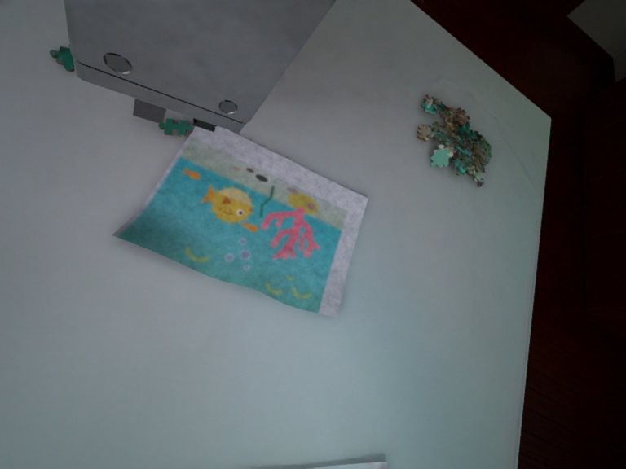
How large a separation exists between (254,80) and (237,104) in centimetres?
1.1

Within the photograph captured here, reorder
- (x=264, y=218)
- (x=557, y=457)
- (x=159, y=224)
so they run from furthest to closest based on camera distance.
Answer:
(x=557, y=457) → (x=264, y=218) → (x=159, y=224)

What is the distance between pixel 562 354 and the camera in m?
1.283

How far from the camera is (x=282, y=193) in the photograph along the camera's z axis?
0.610 ft

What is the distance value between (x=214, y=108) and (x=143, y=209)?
10.8cm

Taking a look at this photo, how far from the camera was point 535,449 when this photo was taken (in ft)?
3.531

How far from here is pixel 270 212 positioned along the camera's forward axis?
17.9 centimetres

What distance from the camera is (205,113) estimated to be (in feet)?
0.254

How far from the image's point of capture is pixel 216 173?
0.174 m

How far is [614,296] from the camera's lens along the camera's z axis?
1.231m

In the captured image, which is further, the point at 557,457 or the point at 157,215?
the point at 557,457

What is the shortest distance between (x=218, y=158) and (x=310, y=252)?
9.5 centimetres

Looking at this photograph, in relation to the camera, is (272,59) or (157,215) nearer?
(272,59)

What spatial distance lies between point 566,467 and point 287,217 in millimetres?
1817

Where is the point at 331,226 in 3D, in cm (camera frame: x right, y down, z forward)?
(1.4, -0.6, 19.2)

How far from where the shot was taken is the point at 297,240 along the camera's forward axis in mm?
180

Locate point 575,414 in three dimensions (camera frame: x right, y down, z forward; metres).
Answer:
(1.288, 0.881, 1.203)

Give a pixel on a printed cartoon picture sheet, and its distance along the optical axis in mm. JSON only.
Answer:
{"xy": [262, 219], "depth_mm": 175}
